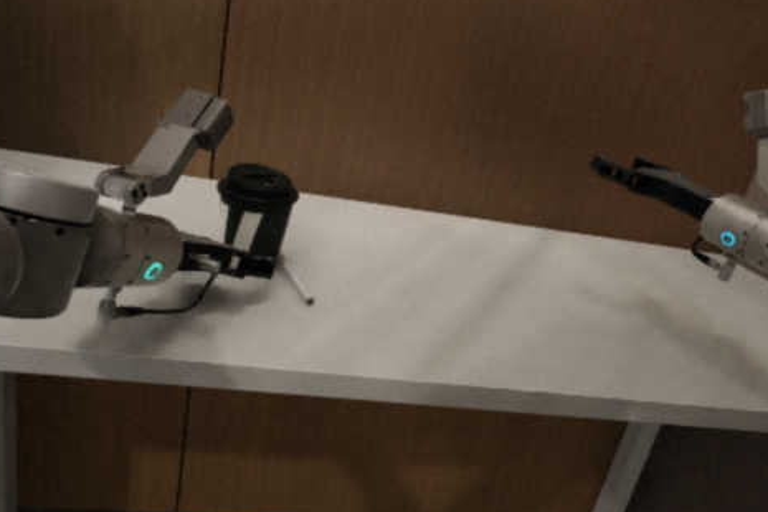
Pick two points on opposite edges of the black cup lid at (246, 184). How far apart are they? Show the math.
Actual size ≈ 8.0 cm
Opposite edges: (216, 184), (292, 184)
Size in the image = 292 − 216 = 76 px
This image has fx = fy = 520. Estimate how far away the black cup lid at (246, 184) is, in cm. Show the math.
Distance from the camera = focal length × actual size / size in the image = 520 × 8.0 / 76 = 54.7 cm
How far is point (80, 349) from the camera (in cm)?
40.2
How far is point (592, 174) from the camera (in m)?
0.958
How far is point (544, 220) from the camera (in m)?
0.976
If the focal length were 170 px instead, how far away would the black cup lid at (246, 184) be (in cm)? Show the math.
Distance from the camera = focal length × actual size / size in the image = 170 × 8.0 / 76 = 17.9 cm
